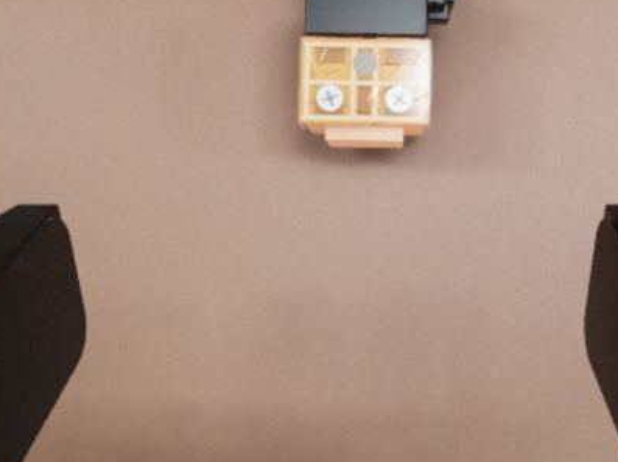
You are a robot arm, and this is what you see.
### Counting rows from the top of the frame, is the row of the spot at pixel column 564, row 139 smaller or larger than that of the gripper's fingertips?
smaller

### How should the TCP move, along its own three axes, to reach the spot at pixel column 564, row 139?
6.0 centimetres to the right, then 2.6 centimetres down, then 10.3 centimetres forward

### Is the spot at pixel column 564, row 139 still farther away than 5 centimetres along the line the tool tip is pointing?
yes

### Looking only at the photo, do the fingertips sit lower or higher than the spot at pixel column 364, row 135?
lower

